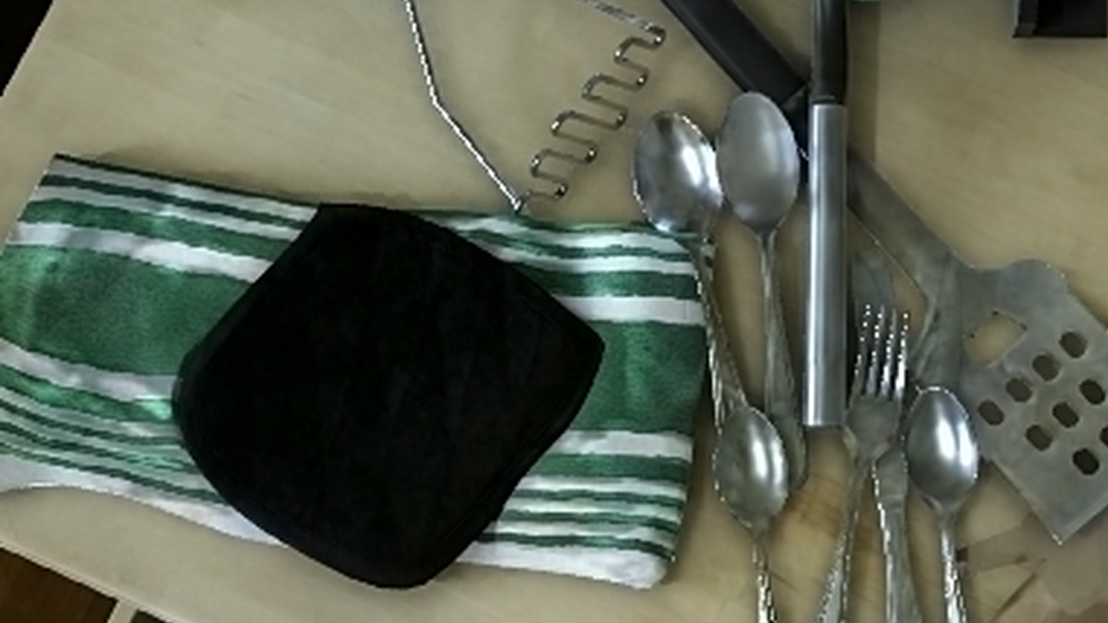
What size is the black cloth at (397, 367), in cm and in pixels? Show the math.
Actual span ≈ 16.7 cm
Opposite edges: (266, 532), (489, 253)
Span in the image = √((489 − 266)² + (532 − 253)²) = 357 px
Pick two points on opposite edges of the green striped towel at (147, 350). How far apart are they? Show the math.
Actual span ≈ 15.6 cm
Opposite edges: (134, 500), (164, 175)
Span in the image = √((164 − 134)² + (500 − 175)²) = 326 px
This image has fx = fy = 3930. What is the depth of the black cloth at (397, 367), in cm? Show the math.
Distance = focal length × actual span ÷ span in the image = 3930 × 16.7 ÷ 357 = 183.8 cm
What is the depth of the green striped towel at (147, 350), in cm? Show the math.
Distance = focal length × actual span ÷ span in the image = 3930 × 15.6 ÷ 326 = 188.1 cm
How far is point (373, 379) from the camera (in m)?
1.852
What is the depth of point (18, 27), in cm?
234.9
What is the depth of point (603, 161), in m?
1.906
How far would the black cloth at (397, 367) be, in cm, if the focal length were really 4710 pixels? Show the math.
Distance = focal length × actual span ÷ span in the image = 4710 × 16.7 ÷ 357 = 220.3 cm
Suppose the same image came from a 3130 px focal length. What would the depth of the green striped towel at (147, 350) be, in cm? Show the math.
Distance = focal length × actual span ÷ span in the image = 3130 × 15.6 ÷ 326 = 149.8 cm
